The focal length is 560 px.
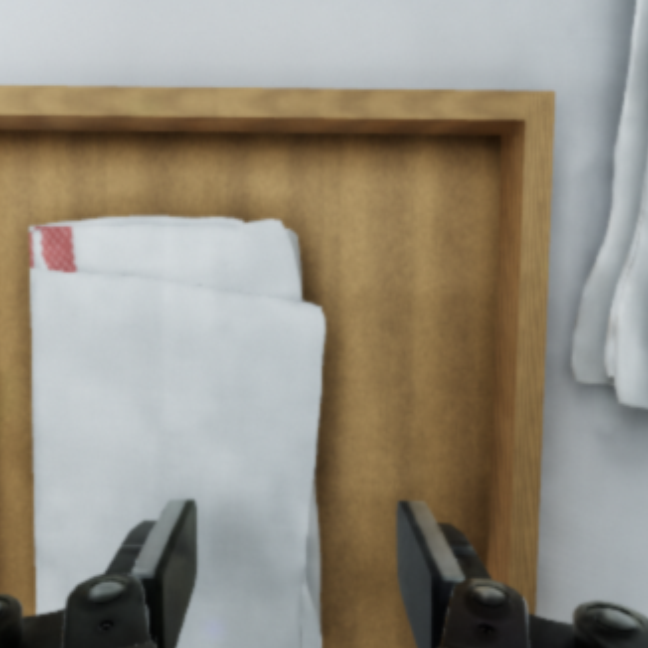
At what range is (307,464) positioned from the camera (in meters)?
0.163

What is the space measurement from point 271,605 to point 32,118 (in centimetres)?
15.5

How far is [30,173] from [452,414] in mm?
151

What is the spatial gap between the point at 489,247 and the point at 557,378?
5.0 cm

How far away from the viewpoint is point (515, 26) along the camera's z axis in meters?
0.177

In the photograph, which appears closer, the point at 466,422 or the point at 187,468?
the point at 187,468

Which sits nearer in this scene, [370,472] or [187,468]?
[187,468]

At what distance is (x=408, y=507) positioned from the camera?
0.441 ft

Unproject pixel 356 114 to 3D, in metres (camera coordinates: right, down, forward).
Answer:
(0.009, -0.058, 0.152)

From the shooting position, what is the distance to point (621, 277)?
177mm

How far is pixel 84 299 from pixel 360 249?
3.30 inches

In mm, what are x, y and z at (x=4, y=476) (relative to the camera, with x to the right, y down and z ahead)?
(-101, 48, 173)

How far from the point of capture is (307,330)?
160 millimetres

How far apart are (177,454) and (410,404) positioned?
73mm

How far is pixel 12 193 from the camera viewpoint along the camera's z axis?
16.4 centimetres

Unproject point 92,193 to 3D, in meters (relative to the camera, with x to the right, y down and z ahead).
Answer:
(-0.071, -0.040, 0.166)

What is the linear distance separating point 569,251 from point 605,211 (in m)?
0.017

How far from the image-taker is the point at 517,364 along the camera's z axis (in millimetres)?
163

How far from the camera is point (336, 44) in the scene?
0.174 m

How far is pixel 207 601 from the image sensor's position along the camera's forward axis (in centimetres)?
16.3
